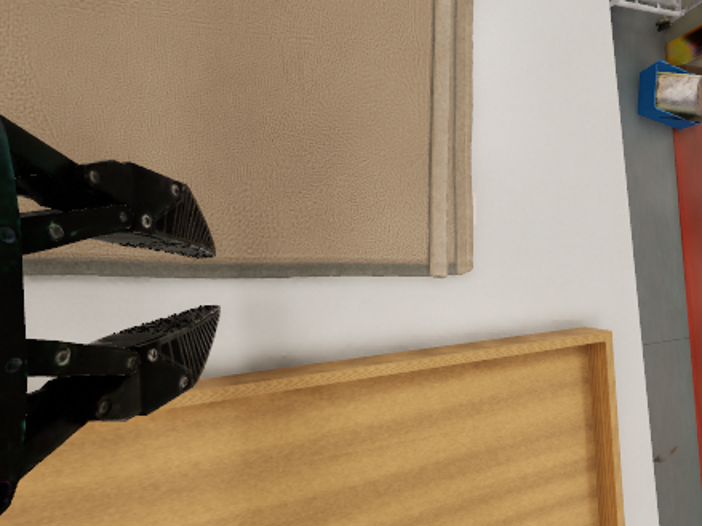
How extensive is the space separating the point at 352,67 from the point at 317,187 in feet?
0.32

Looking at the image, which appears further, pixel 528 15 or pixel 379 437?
pixel 528 15

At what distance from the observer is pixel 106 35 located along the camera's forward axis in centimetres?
21.5

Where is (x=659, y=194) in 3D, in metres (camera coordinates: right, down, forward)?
(1.352, -0.301, 1.491)

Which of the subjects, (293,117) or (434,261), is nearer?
(293,117)

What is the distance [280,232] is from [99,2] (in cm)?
18.2

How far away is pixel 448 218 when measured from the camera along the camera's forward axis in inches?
10.88

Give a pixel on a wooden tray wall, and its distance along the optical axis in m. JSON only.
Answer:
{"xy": [229, 384], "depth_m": 0.210}

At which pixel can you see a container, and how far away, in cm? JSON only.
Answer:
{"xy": [670, 107], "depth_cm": 143.4}

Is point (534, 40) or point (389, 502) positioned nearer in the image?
point (389, 502)

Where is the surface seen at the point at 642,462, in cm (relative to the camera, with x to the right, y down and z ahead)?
(28.6, 19.7, 32.9)

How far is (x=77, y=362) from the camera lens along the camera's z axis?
0.09 meters

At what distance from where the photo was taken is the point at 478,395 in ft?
0.90

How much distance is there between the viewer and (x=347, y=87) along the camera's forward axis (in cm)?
25.7

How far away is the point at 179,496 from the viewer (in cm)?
21.2

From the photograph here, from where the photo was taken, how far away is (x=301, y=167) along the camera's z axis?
245 millimetres

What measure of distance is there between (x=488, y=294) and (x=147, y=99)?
0.29 m

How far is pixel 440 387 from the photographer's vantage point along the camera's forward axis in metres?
0.27

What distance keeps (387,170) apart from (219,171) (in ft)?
0.40
